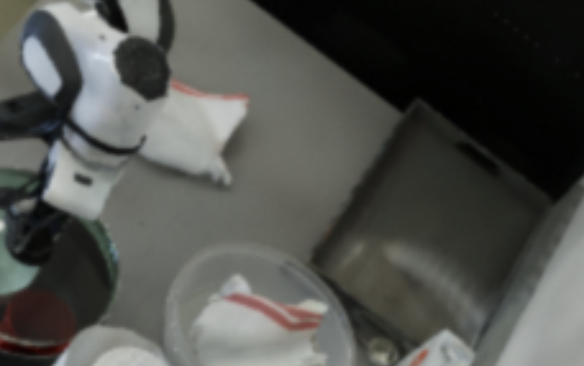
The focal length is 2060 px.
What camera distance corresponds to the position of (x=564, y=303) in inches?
102.19

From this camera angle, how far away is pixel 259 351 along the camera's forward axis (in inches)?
103.77

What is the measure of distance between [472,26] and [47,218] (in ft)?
3.023

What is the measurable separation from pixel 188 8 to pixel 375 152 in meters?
0.345

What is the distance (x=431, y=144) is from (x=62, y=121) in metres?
0.974

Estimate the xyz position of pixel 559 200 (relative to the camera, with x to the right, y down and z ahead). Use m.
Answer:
(0.398, 0.027, 3.055)

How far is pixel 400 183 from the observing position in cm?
299.9

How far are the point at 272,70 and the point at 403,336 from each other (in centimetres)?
47.5

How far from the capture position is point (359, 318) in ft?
9.199

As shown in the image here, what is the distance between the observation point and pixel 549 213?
3.061 meters

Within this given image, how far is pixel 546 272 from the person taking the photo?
2864 millimetres

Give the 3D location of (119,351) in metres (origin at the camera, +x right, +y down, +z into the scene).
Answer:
(-0.189, 0.185, 2.247)

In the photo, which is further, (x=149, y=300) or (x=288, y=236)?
(x=288, y=236)

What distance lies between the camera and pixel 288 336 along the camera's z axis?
8.719 ft

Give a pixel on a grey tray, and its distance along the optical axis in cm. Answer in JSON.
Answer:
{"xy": [454, 270], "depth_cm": 294.7}

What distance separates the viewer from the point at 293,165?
2.929 meters
